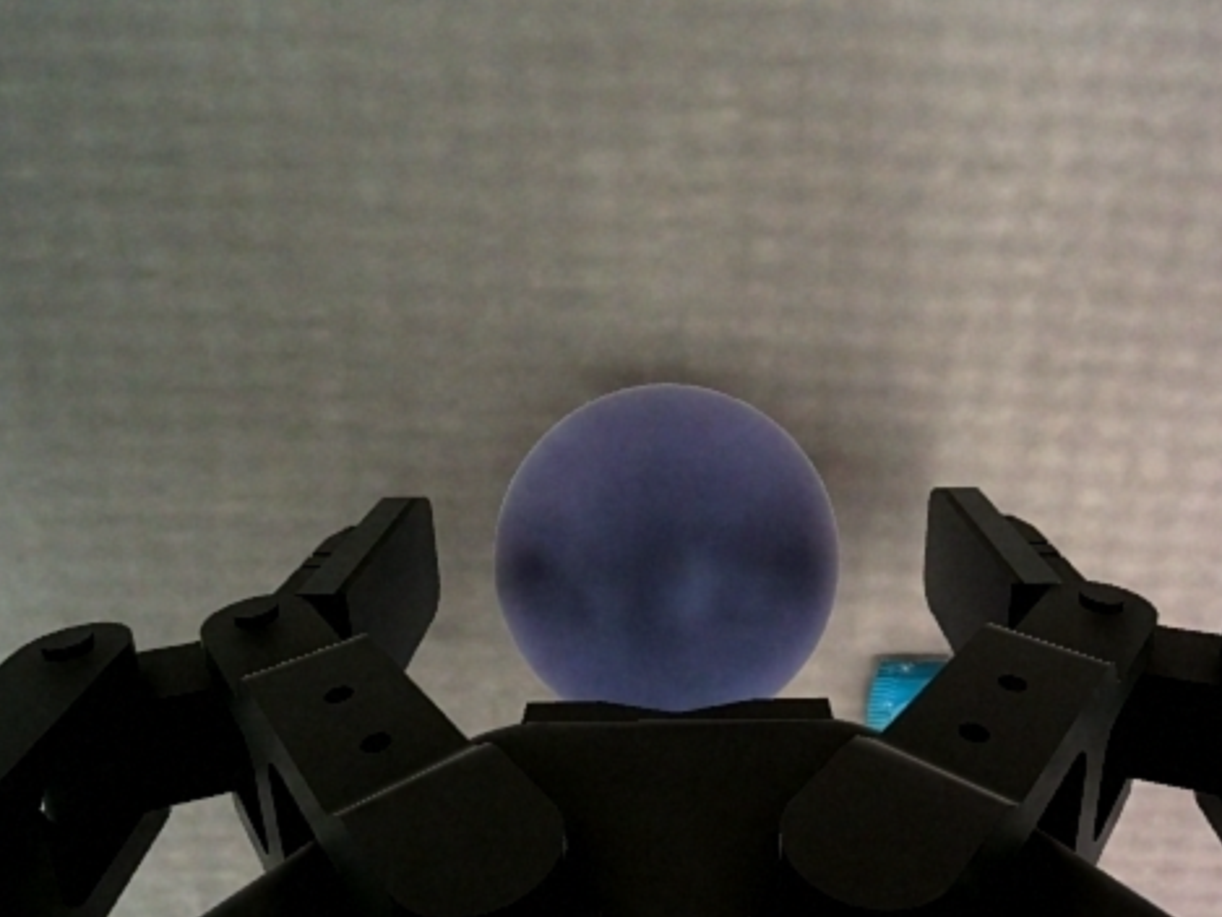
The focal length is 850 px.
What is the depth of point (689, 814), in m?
0.07
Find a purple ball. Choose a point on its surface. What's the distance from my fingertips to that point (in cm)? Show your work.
Where the fingertips would meet: at (680, 530), depth ≈ 15.3 cm
Purple ball: at (608, 558), depth ≈ 12.9 cm
Ahead = object depth - fingertip depth = 12.9 - 15.3 = -2.4 cm
Right of the fingertips ≈ -1.1 cm
Down from the fingertips ≈ 0.1 cm
Total distance = sqrt(ahead^2 + right^2 + down^2) = sqrt((-2.4)^2 + (-1.1)^2 + 0.1^2) = 2.6 cm
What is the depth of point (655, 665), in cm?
13.1
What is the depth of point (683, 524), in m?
0.13
